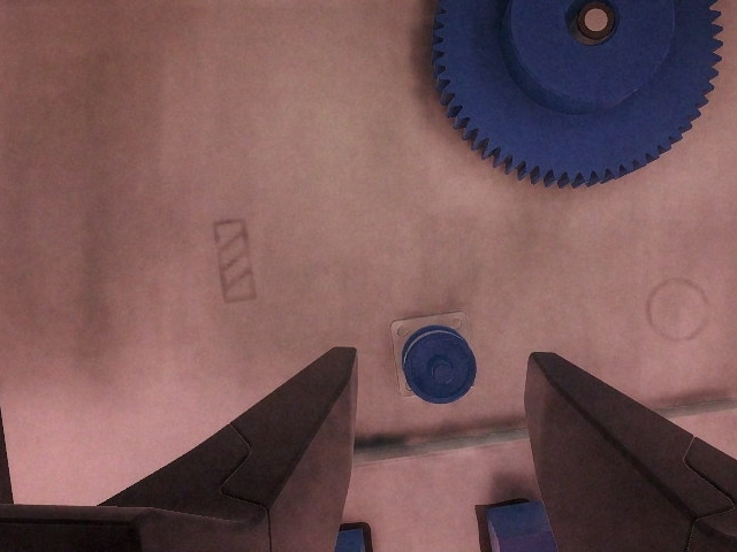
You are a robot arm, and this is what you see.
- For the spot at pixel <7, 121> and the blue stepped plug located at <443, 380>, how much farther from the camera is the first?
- 1.5 inches.
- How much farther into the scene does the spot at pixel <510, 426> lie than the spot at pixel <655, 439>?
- 2.9 inches.
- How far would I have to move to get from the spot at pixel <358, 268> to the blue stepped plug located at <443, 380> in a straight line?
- 1.7 inches.
